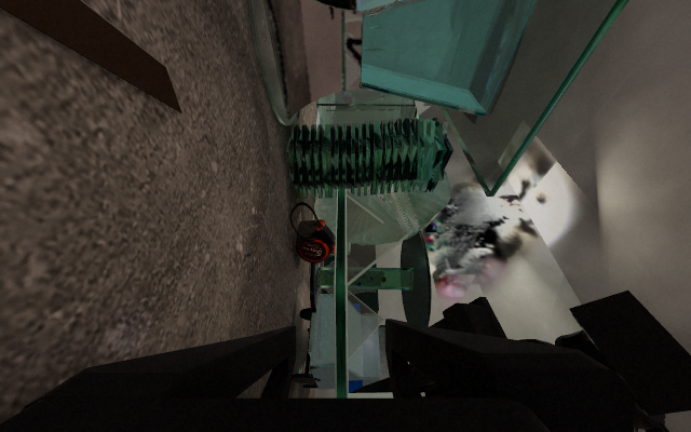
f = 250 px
(1) is pixel [625, 355] closer than 0.05 metres to the camera
Solution: No
(2) What depth does the camera see pixel [356, 35] at? [m] Number only.
Solution: 0.269
(3) From where the camera sits, does pixel [80, 393] lie nearer than the flat brown strip at [55, 17]?
Solution: Yes
(4) Which one is deeper in the image, pixel [308, 42] or pixel [422, 152]?
Solution: pixel [422, 152]
(5) Does pixel [269, 19] lie farther from the camera than pixel [402, 147]?
Solution: No
(6) How far is pixel [402, 147] to the flat brown strip at [55, 17]? [m] Number only.
Solution: 0.343
(7) Estimate the true distance between pixel [308, 42] and pixel [625, 355]. [m] Number only.
Solution: 0.344
